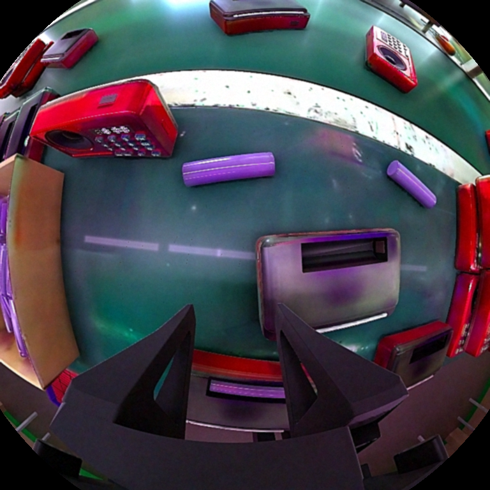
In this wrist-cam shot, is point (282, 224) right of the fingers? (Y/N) Y
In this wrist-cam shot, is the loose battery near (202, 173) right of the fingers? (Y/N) N
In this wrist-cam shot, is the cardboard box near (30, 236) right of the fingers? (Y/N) N
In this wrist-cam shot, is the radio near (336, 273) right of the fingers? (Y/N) Y
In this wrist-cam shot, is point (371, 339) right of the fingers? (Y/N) Y
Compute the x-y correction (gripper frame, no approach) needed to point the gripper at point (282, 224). right by 1.4 inches; up by 1.1 inches
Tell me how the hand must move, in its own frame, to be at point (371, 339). right by 5.2 inches; down by 2.9 inches; forward by 0.7 inches
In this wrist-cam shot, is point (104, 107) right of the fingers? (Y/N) N
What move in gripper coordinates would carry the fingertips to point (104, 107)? left by 2.8 inches; up by 4.6 inches; forward by 0.8 inches
